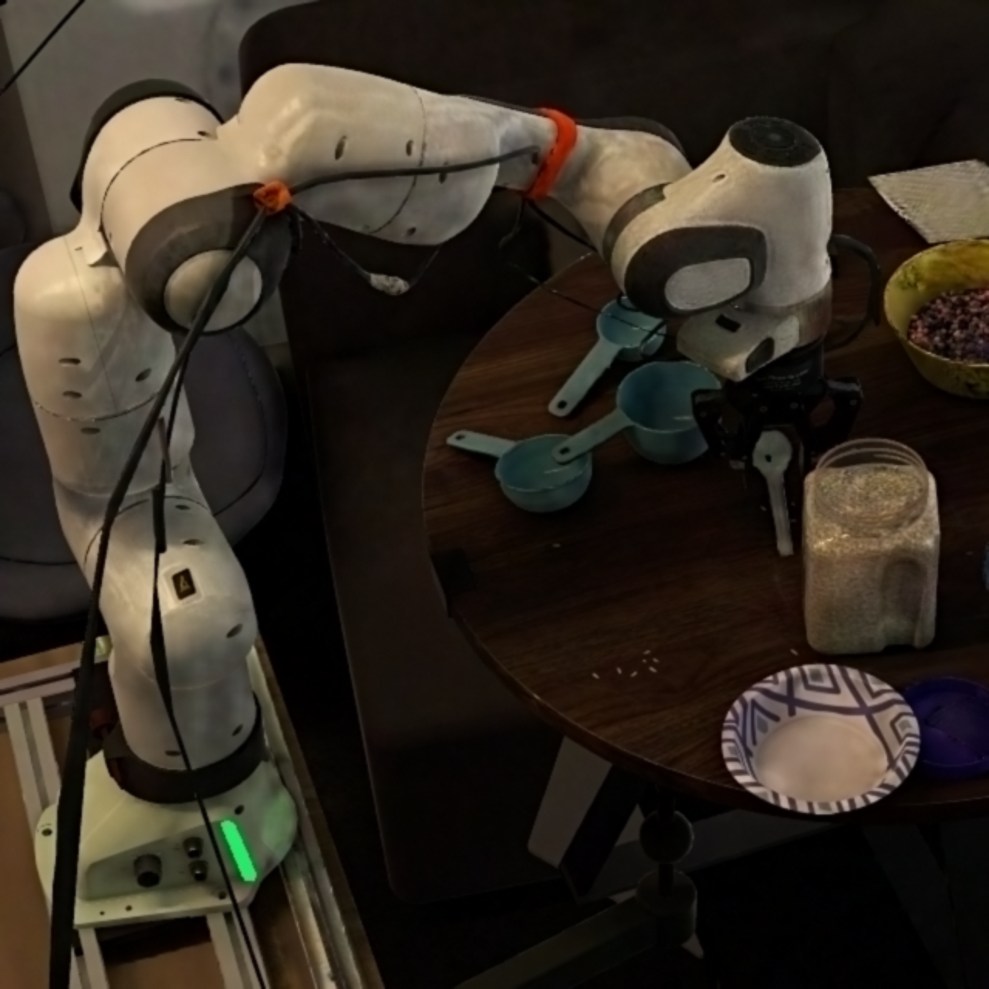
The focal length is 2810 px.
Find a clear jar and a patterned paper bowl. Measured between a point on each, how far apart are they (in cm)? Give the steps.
Clear jar: at (858, 569), depth: about 215.4 cm
Patterned paper bowl: at (818, 730), depth: about 216.7 cm
Difference in the image plane: about 12.8 cm
Depth difference = 216.7 - 215.4 = 1.3 cm
Total distance = sqrt(difference in the image plane^2 + depth difference^2) = sqrt(12.8^2 + 1.3^2) = 12.9 cm
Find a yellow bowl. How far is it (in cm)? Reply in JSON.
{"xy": [961, 261], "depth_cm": 249.6}
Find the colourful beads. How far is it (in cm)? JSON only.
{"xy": [938, 314], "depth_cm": 248.0}
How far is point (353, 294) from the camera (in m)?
3.594
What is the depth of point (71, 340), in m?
1.964
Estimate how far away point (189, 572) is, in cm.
209.1
